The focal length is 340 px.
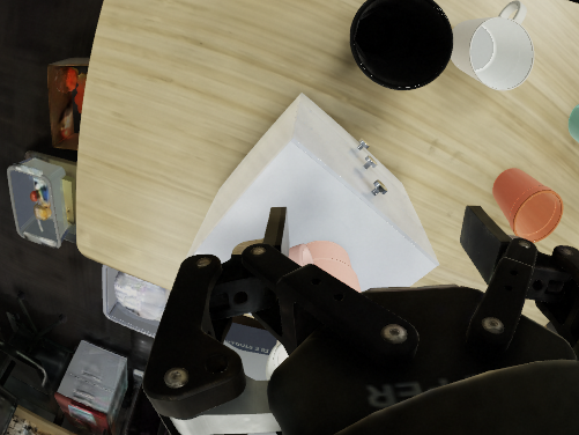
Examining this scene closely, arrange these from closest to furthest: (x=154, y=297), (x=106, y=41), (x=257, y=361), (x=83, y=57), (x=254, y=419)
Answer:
1. (x=254, y=419)
2. (x=106, y=41)
3. (x=257, y=361)
4. (x=154, y=297)
5. (x=83, y=57)

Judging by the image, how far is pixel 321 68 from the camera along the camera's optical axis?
0.348 meters

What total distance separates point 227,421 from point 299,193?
193 mm

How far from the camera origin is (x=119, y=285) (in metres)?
1.036

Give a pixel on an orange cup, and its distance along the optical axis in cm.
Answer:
(527, 198), 32.0 cm

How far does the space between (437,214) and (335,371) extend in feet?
1.354

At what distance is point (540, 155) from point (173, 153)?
48.6 centimetres

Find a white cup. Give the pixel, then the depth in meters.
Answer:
(492, 57), 0.313 meters

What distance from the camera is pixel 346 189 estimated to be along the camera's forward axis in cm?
24.5

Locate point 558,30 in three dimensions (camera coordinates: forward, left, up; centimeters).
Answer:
(28.1, -32.1, 23.6)

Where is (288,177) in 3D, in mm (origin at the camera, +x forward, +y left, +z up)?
(243, 1, 28)

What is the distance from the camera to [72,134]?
130.5 centimetres

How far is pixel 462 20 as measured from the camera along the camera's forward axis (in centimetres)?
30.0

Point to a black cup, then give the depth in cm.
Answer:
(407, 24), 26.7 cm

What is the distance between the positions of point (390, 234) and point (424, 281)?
28.4cm

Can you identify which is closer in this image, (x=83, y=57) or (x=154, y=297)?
(x=154, y=297)

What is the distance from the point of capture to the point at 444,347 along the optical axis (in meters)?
0.073

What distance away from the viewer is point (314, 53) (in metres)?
0.340

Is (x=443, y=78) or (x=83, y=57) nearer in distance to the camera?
(x=443, y=78)

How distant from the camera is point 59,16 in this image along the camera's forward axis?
1040mm
